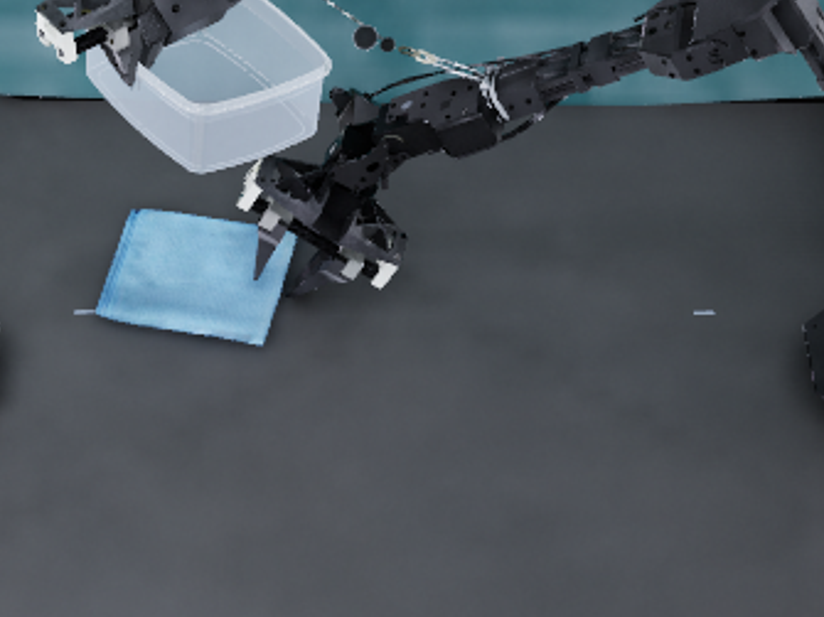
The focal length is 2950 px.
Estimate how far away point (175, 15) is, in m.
2.33
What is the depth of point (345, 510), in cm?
247.4
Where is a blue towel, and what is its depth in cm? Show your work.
Position in the image: (207, 276)
Opposite edges: (113, 260), (280, 288)
Size in pixels = √((280 − 113)² + (288 − 260)²) = 169 px
Actual size ≈ 15.7 cm
Distance = focal length × actual size / size in pixels = 2950 × 15.7 / 169 = 274.1 cm
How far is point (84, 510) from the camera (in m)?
2.48
